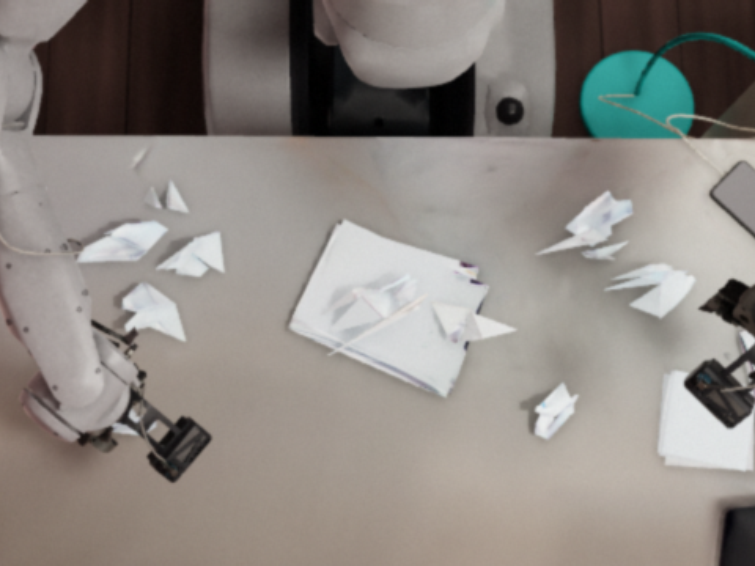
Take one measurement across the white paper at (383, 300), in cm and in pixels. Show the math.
Physical span ≈ 12.0 cm
Edges: (332, 327), (416, 283)
Span in the image = √((416 − 332)² + (327 − 283)²) = 95 px
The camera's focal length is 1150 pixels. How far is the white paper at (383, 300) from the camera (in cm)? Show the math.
Distance = focal length × physical span / span in the image = 1150 × 12.0 / 95 = 145.3 cm
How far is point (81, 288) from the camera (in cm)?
110.4
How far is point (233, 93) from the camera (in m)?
1.94
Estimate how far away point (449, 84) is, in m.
2.07
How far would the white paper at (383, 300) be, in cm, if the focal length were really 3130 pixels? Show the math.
Distance = focal length × physical span / span in the image = 3130 × 12.0 / 95 = 395.4 cm
